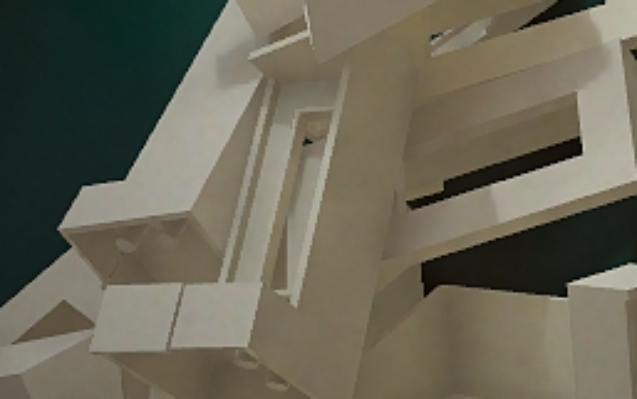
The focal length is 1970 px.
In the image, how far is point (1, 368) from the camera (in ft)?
1.90

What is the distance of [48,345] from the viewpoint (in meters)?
0.58

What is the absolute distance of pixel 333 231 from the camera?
0.51 metres

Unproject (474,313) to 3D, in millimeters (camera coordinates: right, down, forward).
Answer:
(43, 31, 540)

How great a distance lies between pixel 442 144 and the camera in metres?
0.54

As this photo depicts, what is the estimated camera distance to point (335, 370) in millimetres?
509

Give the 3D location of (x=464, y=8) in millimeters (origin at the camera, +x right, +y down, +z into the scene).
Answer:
(44, -57, 590)

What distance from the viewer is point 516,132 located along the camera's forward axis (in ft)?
1.83

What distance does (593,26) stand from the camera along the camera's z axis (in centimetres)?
53.3

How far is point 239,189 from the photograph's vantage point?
1.837 ft

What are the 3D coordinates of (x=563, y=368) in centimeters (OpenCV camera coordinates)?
(6.5, 4.5, 51.9)

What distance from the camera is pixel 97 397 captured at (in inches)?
22.31
